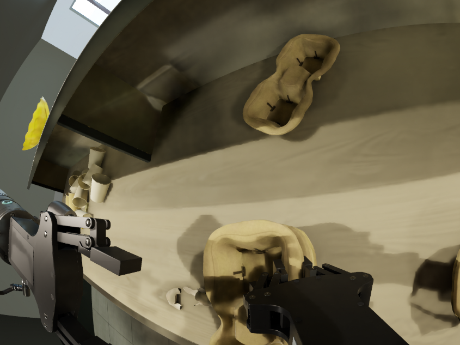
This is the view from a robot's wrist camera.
- gripper-frame up/down to the crumpled paper scrap @ (198, 296) (cm): 11.8 down
- forward distance from the jaw tips along the gripper's pointing direction to the crumpled paper scrap @ (198, 296) (cm): 13.4
- the crumpled paper scrap @ (198, 296) lateral displacement from the fingertips (cm): 11.4 left
